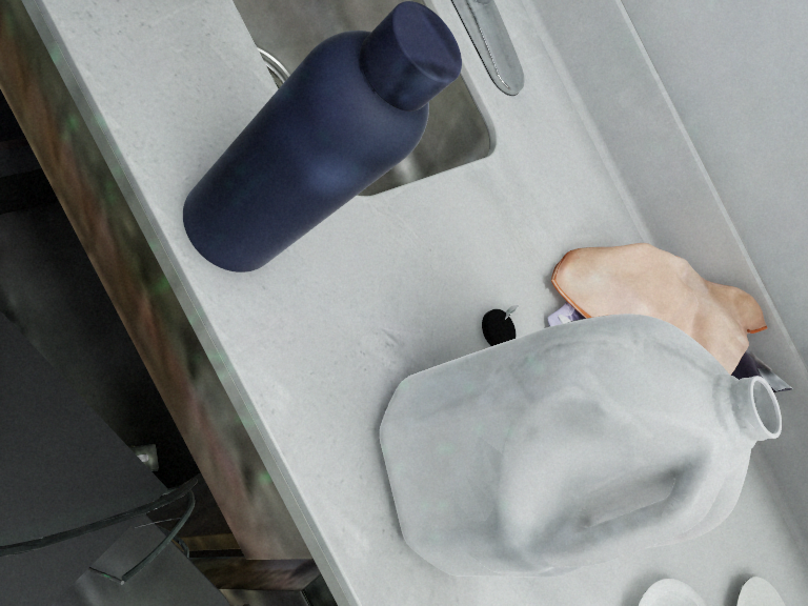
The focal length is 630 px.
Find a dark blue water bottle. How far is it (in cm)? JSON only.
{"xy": [356, 132], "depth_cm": 30.6}
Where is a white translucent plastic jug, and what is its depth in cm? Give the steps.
Location: (560, 495)
Endpoints: (393, 496), (773, 390)
Apparent size = sqrt((773 - 393)^2 + (496 - 390)^2) = 395 px
Real size: about 24.8 cm
Distance = focal length * real size / apparent size = 630 * 24.8 / 395 = 39.6 cm
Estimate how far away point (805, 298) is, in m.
0.760
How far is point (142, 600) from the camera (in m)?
0.460
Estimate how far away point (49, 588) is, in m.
0.388
